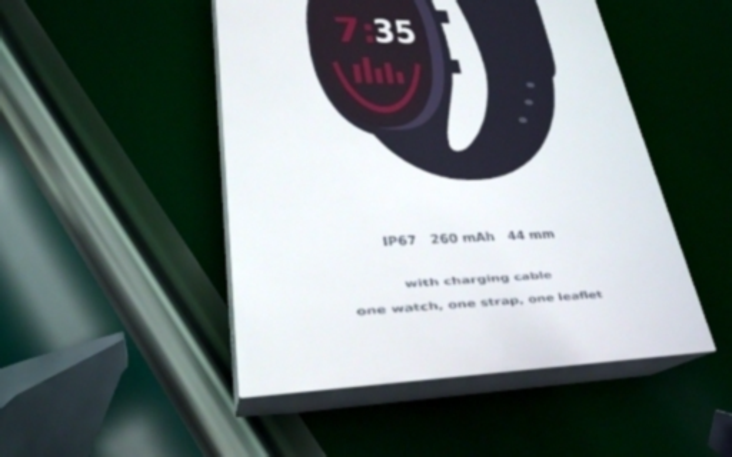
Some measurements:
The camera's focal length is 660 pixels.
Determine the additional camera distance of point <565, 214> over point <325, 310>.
2.0 cm
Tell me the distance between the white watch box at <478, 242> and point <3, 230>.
9.9 cm
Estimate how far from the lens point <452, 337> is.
12.8 cm
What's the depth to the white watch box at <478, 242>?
13.8 cm
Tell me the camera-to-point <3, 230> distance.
14.0 cm
